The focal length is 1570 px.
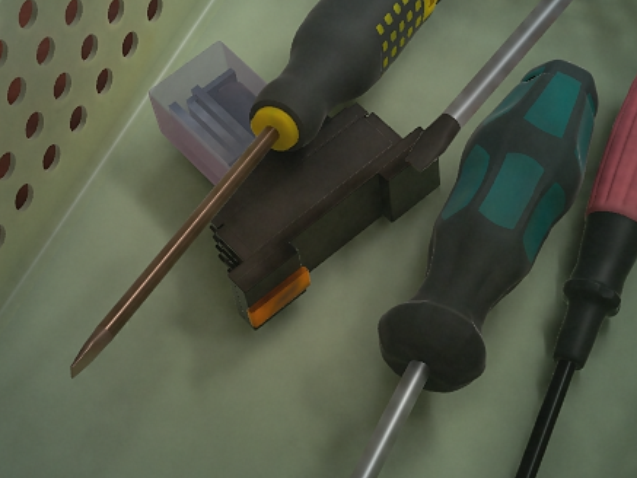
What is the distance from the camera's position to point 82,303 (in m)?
0.450

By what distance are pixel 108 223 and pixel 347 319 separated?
0.079m

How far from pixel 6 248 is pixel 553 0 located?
190mm

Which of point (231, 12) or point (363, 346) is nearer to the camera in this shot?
point (363, 346)

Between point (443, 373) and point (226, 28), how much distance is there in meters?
0.154

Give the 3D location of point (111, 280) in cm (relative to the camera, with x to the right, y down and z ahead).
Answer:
(-6.0, 1.2, 45.3)

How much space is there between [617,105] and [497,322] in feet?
0.265

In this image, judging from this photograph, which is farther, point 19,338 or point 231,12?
point 231,12

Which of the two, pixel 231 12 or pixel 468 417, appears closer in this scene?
pixel 468 417

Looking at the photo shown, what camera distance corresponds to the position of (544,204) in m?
0.423

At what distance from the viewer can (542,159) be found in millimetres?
422

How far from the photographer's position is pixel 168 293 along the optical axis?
0.448m

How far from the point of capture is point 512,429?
417 millimetres

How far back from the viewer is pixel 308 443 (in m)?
0.420

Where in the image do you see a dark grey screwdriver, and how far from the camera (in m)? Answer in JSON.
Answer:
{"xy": [381, 10], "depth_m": 0.450}

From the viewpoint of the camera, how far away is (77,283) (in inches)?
17.84

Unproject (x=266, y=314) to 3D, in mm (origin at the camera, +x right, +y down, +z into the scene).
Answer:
(-14, 21, 431)

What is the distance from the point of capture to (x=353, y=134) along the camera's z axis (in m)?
0.443
